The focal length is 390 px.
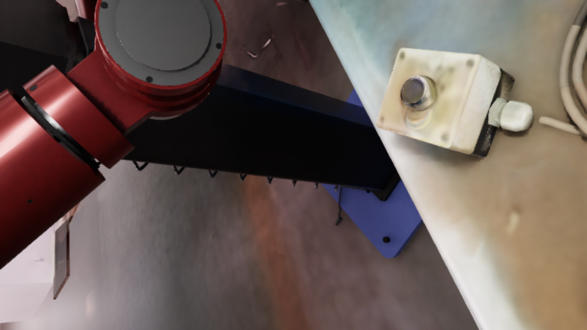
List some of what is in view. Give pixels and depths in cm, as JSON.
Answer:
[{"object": "push button box", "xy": [416, 96], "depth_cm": 30.6}, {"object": "coiled grey cable", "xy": [556, 123], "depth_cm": 29.4}]

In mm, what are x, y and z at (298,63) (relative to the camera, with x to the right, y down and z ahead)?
(18, -376, 1460)

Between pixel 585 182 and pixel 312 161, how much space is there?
582 mm

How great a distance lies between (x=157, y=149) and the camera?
0.639m

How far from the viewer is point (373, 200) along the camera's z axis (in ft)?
3.527

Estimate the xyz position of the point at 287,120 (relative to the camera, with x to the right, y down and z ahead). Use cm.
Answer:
(-1.2, -8.4, 73.5)

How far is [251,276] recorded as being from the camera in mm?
1534

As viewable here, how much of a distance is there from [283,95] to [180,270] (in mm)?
1524

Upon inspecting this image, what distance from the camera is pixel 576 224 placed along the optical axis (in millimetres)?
281

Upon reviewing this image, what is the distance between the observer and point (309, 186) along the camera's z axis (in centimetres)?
133.6

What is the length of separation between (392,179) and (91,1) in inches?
30.50

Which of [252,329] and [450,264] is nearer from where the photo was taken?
[450,264]

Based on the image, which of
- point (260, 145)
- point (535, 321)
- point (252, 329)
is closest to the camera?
point (535, 321)

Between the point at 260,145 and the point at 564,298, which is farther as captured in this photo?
the point at 260,145

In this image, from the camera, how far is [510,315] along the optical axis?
0.307 meters

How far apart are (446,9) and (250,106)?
374 millimetres

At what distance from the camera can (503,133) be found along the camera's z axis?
327 mm

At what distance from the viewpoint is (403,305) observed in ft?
3.301
